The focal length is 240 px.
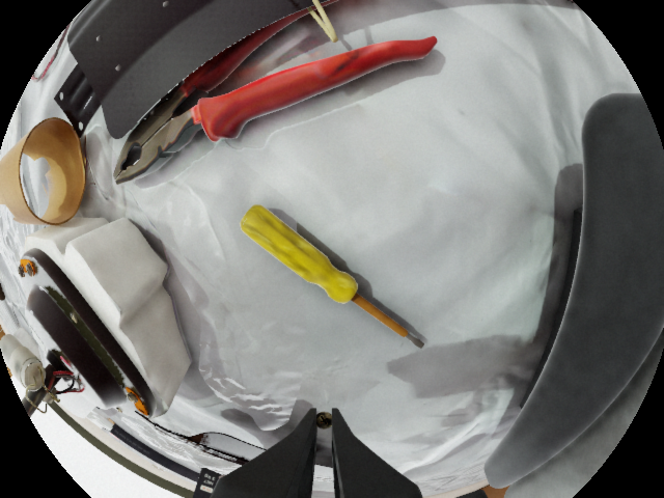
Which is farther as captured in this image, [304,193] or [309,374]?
[309,374]

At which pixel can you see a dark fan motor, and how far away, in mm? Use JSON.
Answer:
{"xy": [104, 383], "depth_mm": 98}

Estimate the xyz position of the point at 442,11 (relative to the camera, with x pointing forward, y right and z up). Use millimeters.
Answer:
(79, 65, 139)

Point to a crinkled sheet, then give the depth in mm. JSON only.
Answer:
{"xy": [216, 251], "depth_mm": 124}

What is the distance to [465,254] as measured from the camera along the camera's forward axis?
137mm

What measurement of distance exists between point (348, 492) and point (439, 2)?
218mm

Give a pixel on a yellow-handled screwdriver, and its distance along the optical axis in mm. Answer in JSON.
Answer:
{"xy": [257, 226], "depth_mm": 114}

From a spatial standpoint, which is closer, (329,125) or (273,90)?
(273,90)

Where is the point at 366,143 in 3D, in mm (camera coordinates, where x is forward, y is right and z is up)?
(114, 18, 54)

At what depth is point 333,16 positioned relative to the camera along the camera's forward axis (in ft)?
0.278

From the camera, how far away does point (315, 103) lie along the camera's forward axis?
106 mm

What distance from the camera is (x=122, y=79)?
0.241ft

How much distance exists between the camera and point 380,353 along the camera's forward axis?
17.0 centimetres

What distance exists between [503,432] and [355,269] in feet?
1.628

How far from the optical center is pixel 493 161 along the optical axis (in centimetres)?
11.5

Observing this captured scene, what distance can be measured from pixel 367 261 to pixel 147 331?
0.501 feet

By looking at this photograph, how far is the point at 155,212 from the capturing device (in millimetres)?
127

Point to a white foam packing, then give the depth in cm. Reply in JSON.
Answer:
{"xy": [131, 293], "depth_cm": 10.2}

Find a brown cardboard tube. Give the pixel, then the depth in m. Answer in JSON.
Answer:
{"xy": [72, 173], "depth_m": 0.110}

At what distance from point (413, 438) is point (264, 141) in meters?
0.376

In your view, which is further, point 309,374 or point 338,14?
point 309,374

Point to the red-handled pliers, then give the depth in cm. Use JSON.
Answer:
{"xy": [182, 126], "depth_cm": 9.4}

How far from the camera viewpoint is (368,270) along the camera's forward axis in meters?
0.142
